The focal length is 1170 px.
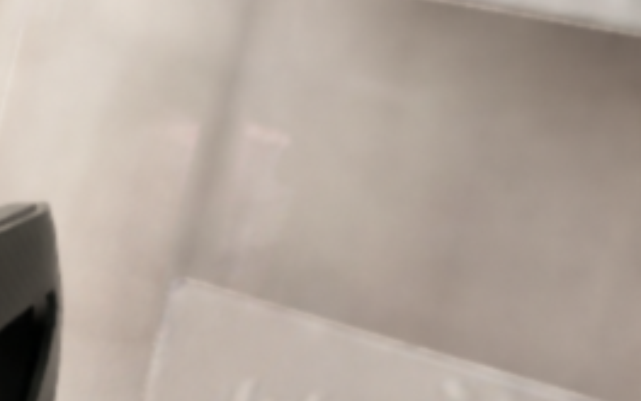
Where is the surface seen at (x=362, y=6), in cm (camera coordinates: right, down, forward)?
(1.0, -4.7, 28.1)

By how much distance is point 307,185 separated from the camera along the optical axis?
283 mm

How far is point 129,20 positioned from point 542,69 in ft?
0.384

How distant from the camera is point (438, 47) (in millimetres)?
271

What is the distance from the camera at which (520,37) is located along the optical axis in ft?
0.861

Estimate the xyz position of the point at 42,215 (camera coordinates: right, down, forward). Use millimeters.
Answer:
(-28, 1, 118)

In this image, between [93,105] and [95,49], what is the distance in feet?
0.050

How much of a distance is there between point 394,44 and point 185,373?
95mm

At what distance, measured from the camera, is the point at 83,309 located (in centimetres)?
31.5

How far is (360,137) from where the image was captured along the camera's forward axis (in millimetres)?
278

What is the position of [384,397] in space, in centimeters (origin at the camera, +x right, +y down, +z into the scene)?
(1.2, 3.6, 21.4)

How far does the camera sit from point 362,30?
0.280m

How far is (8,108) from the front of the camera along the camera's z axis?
32.2 cm

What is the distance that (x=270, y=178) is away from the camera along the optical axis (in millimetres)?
287

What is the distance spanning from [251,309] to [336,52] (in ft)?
0.270

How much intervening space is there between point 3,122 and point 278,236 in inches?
3.57

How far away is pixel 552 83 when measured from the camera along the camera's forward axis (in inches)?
10.15
